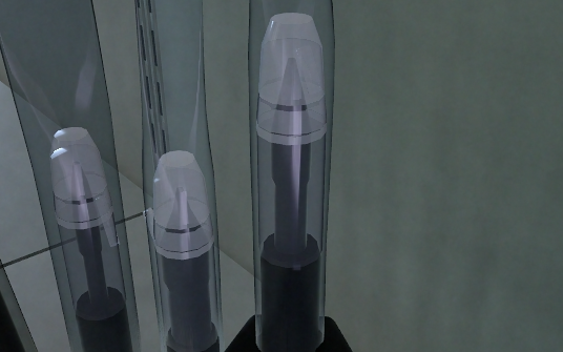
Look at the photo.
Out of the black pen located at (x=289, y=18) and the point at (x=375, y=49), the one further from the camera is the point at (x=375, y=49).
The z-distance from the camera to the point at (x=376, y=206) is twenty-one centimetres.
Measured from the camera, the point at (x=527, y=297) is seventeen centimetres away.
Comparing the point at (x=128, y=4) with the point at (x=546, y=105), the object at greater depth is the point at (x=128, y=4).
